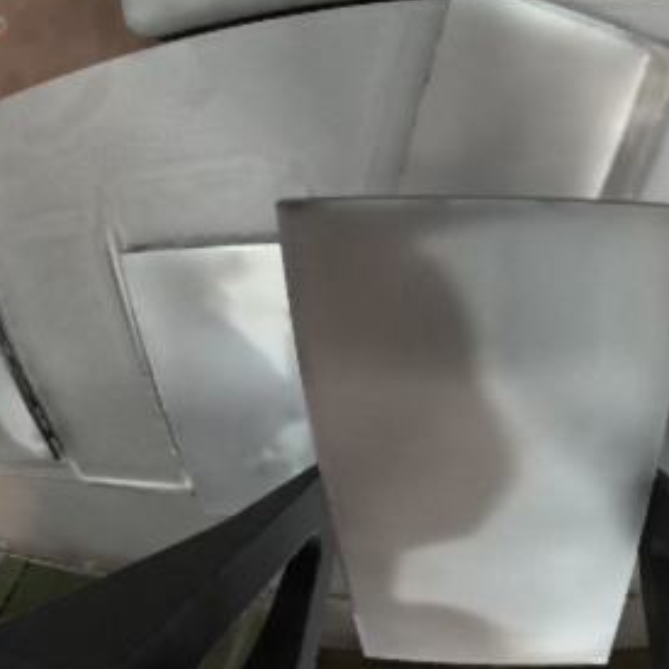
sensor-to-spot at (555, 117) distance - 13 centimetres.
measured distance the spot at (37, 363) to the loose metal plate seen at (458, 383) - 19 centimetres.
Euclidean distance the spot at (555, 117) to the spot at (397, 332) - 8 centimetres.
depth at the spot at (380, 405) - 10 centimetres.
